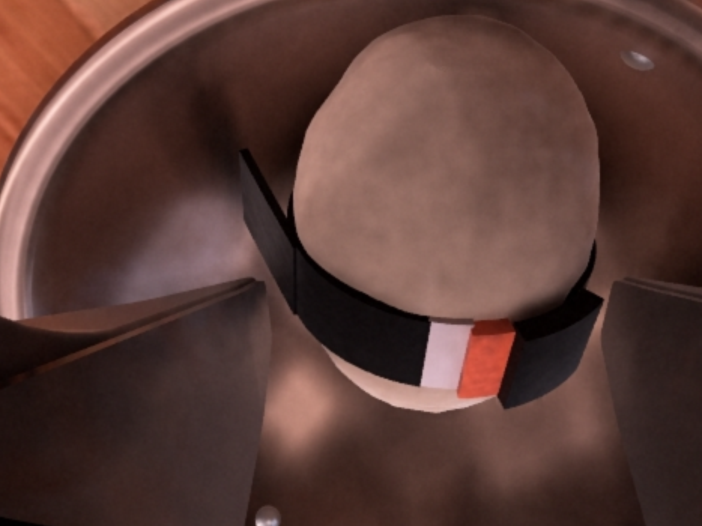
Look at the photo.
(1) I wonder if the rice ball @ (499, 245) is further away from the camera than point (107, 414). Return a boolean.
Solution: true
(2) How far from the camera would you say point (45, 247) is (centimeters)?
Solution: 11.3cm
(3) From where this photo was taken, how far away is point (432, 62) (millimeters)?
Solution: 95mm
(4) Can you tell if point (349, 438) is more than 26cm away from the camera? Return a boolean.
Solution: false
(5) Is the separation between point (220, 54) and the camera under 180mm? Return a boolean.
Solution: true
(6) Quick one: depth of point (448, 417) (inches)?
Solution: 5.9in
